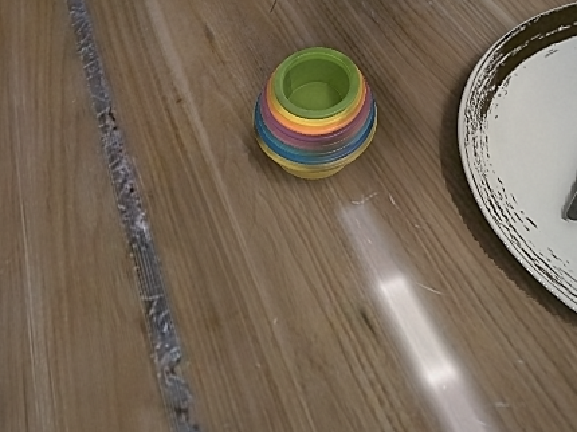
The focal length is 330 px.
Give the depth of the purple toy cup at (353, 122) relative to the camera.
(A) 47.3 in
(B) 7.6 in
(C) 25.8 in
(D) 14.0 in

(B)

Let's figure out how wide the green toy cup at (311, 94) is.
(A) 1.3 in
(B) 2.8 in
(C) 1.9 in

(C)

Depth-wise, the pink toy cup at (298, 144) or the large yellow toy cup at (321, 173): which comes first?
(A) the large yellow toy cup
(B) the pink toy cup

(B)

